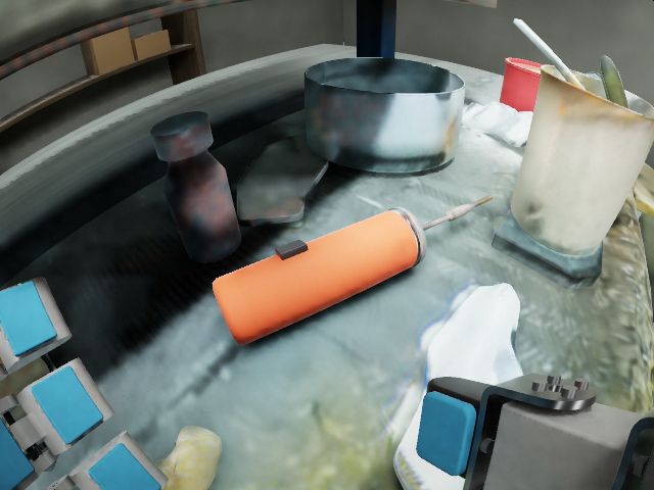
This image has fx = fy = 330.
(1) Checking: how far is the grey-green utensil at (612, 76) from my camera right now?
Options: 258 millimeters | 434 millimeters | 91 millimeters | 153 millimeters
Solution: 153 millimeters
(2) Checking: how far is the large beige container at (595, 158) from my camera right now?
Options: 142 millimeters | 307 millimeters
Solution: 142 millimeters
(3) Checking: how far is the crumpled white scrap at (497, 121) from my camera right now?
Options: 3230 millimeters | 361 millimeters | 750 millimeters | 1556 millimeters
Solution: 361 millimeters
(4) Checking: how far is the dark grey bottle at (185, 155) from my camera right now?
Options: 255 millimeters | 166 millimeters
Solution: 166 millimeters
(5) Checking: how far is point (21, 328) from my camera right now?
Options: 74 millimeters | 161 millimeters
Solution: 74 millimeters
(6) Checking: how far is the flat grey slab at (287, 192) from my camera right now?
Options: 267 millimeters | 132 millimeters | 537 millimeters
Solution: 267 millimeters
